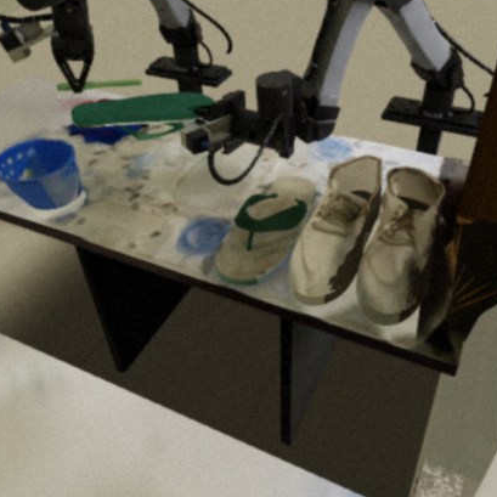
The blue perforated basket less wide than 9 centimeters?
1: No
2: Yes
1
